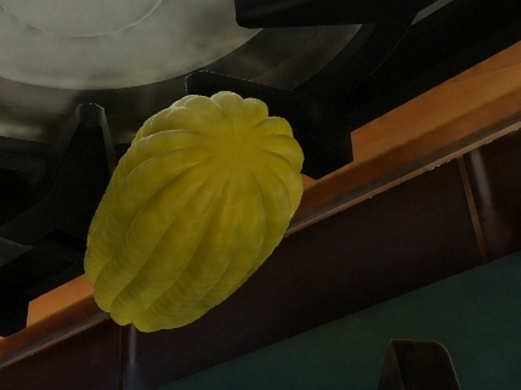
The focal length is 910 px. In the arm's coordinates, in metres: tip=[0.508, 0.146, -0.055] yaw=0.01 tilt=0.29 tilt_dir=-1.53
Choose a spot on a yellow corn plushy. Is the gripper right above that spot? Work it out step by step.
Yellow corn plushy: at (148, 241)
Spot straight below the gripper: (154, 234)
Offset right in the image ≈ -0.001 m
Offset up in the image ≈ -0.002 m
Image right, in the arm's axes = (cos(yaw), sin(yaw)) = (cos(0.01), sin(0.01)) = (1.000, 0.010)
Image up, in the arm's axes = (-sin(yaw), cos(yaw)) = (-0.010, 1.000)
Move = offset right × image right + offset up × image up = -0.001 × (1.000, 0.010) + (-0.002) × (-0.010, 1.000) = (-0.001, -0.002) m
New position = tip + move = (0.508, 0.146) + (-0.001, -0.002) = (0.507, 0.144) m
Length of the move = √((-0.001)² + (-0.002)²) = 0.002 m
Lined up (within 0.02 m)? 0.002 < 0.02, so yes
